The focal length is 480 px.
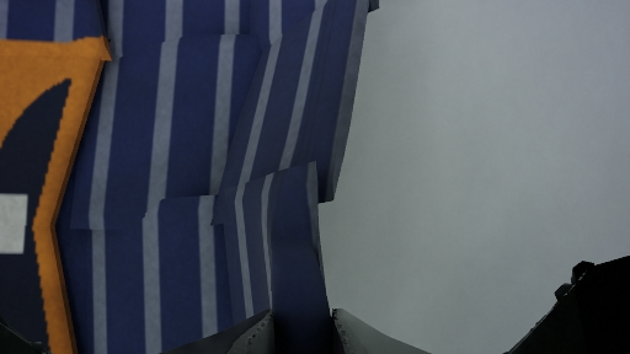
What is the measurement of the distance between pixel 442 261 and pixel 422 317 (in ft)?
0.094

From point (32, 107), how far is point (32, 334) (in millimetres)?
95

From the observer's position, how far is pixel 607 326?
19mm

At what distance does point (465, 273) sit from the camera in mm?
235

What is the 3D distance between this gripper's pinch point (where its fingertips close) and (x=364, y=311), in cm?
12.4

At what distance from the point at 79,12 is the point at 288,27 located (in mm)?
92

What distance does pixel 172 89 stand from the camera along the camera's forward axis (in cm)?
21.0

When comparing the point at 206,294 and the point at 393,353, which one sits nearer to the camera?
the point at 393,353

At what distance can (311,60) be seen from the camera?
0.176 m

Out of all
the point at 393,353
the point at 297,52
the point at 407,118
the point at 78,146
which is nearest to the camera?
the point at 393,353

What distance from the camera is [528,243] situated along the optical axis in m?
0.240

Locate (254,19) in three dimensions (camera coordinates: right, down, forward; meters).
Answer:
(-0.027, -0.071, 0.216)

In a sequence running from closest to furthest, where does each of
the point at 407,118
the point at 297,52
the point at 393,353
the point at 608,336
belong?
the point at 608,336 < the point at 393,353 < the point at 297,52 < the point at 407,118

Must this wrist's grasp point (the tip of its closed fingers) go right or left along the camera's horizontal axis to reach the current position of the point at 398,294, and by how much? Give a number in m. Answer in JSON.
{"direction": "right", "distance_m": 0.043}

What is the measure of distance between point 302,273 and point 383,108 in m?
0.144

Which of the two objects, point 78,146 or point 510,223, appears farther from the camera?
point 510,223

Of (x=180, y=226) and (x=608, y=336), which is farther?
(x=180, y=226)

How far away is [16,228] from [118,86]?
0.074 m

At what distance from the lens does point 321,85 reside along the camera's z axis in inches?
6.46

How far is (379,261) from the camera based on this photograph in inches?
9.05

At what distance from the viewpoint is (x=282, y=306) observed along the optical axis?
10.5cm

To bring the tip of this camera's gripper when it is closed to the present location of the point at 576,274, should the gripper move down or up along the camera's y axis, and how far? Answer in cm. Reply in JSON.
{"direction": "up", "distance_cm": 2.5}

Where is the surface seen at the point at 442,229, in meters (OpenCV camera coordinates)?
(0.062, 0.026, 0.235)

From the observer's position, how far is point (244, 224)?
170mm

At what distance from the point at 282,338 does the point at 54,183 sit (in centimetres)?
14.9

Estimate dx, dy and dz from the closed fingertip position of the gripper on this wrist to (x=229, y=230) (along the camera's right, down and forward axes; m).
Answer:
(-0.030, -0.008, 0.072)

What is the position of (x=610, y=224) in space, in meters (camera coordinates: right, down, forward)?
(0.152, 0.024, 0.246)
